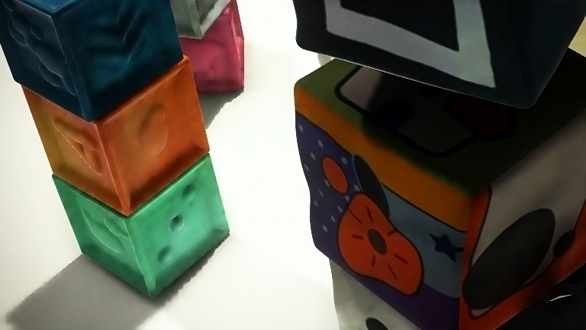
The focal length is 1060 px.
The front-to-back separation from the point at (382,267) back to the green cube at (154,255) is 6 inches.
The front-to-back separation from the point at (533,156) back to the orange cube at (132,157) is 6 inches.
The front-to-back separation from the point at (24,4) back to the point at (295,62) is 9 inches.
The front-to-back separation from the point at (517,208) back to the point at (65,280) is 8 inches.
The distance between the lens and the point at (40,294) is 20 inches.
